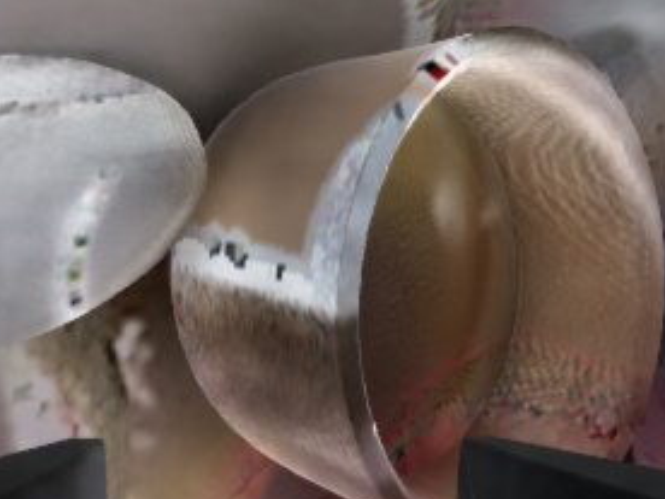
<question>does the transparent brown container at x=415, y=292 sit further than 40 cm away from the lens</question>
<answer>No.</answer>
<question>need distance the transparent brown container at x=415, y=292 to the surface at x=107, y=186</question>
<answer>4.3 cm</answer>
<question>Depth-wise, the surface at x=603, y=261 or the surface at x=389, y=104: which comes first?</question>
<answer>That's the surface at x=389, y=104.</answer>
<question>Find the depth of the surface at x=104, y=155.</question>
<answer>Its depth is about 14.5 cm.</answer>
